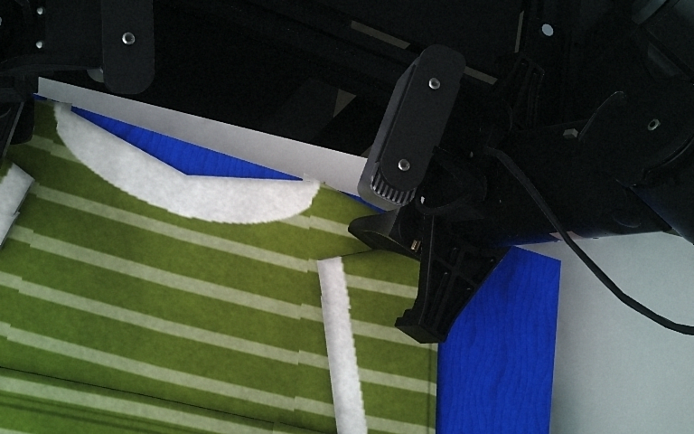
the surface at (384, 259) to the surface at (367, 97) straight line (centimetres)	21.9
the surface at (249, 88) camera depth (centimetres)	143.7
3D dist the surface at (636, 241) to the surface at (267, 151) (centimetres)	27.0
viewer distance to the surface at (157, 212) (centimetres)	87.8
